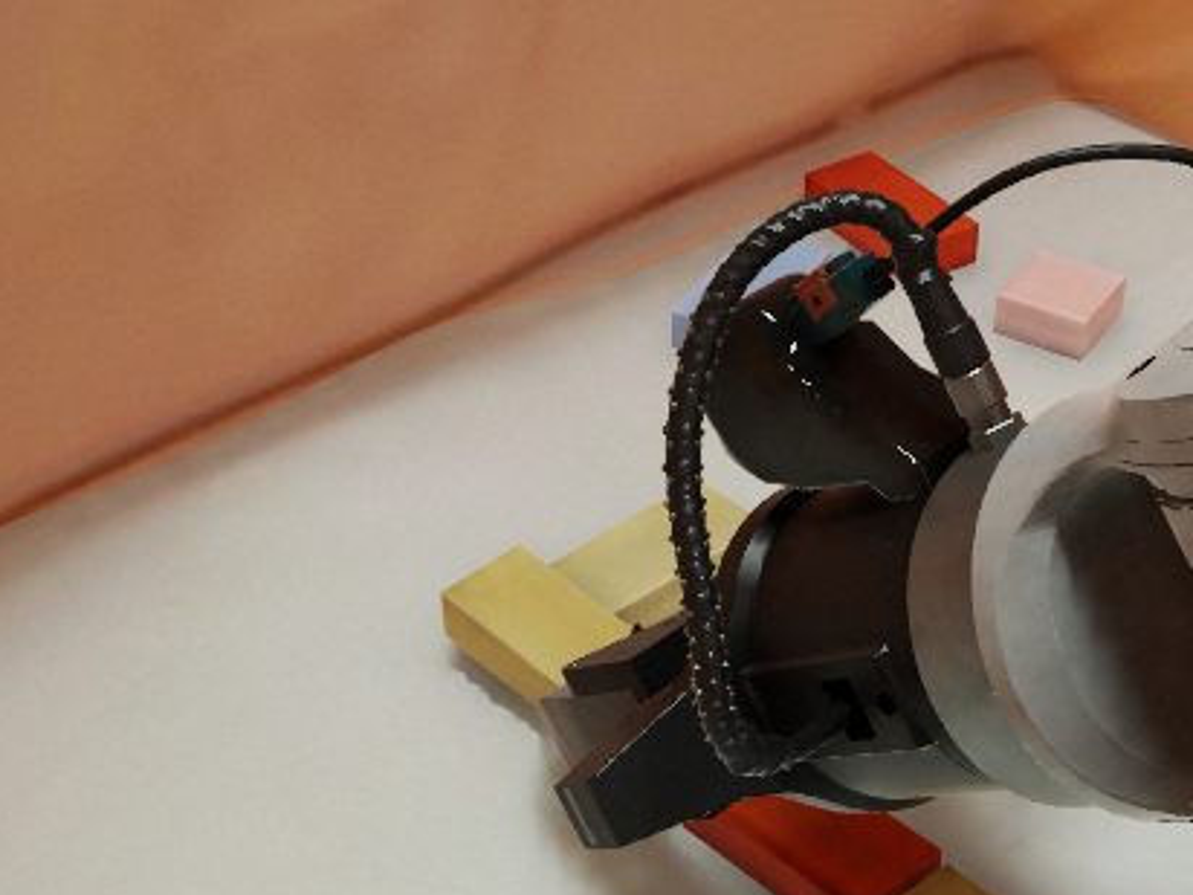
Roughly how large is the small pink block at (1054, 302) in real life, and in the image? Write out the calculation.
Actual span ≈ 3.6 cm
Opposite edges: (1005, 286), (1114, 322)
Apparent span = sqrt((1114 - 1005)^2 + (322 - 286)^2) = 115 px
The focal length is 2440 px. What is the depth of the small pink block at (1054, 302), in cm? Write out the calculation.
Distance from the camera = focal length * actual span / apparent span = 2440 * 3.6 / 115 = 76.4 cm
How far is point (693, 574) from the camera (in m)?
0.451
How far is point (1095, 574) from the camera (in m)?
0.432
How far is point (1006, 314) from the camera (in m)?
0.754
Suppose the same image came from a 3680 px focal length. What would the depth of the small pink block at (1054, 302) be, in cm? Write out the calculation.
Distance from the camera = focal length * actual span / apparent span = 3680 * 3.6 / 115 = 115.2 cm
